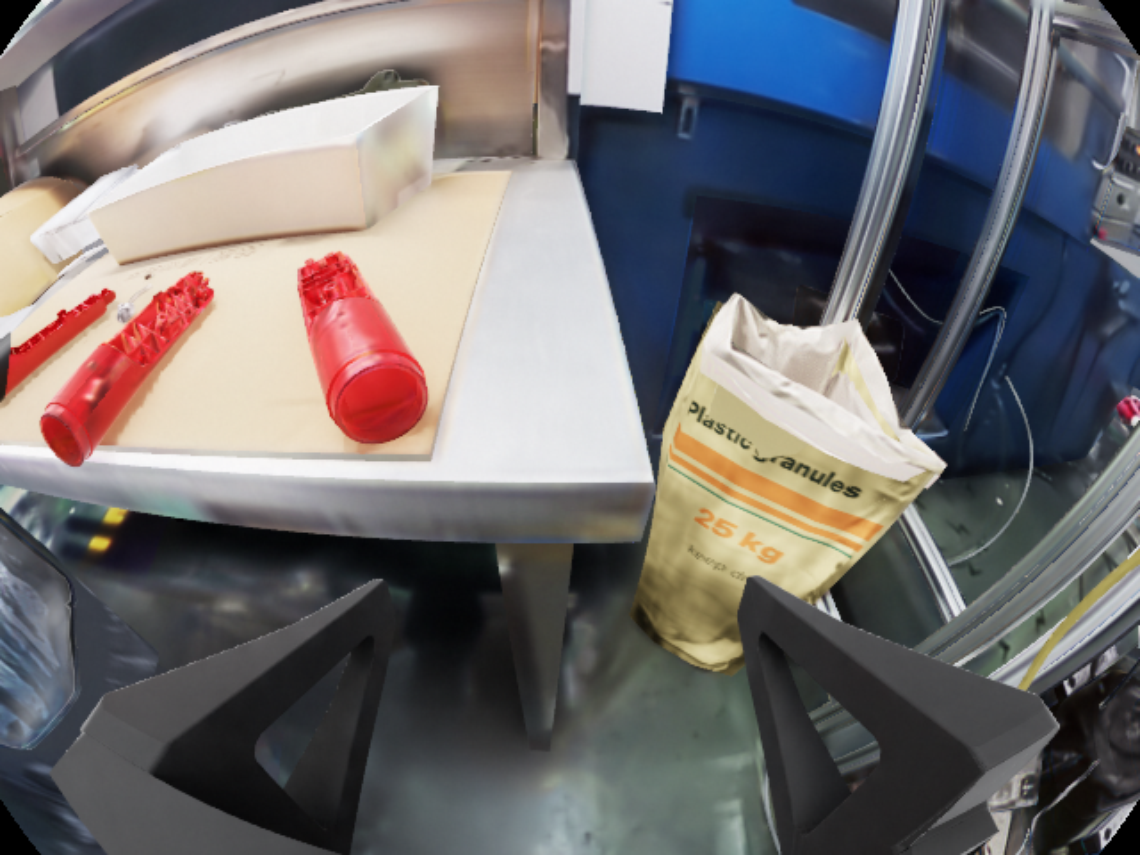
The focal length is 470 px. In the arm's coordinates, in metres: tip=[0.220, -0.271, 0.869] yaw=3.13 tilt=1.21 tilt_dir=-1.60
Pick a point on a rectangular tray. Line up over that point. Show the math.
Rectangular tray: at (307, 170)
Going straight down, the gripper lands at: (550, 787)
Gap right in the picture: about -0.195 m
Gap up in the picture: about 0.276 m
Picture right, in the arm's axes = (cos(yaw), sin(yaw)) = (cos(3.13), sin(3.13)) = (-1.000, 0.012)
Picture up, in the arm's axes = (-sin(yaw), cos(yaw)) = (-0.012, -1.000)
Move = gap right * picture right + gap up * picture up = -0.195 * (-1.000, 0.012) + 0.276 * (-0.012, -1.000) = (0.192, -0.278) m
New position = tip + move = (0.220, -0.271) + (0.192, -0.278) = (0.412, -0.549) m
Length of the move = sqrt(0.192^2 + (-0.278)^2) = 0.338 m
Lined up before the move (within 0.02 m)? 0.338 >= 0.02, so no
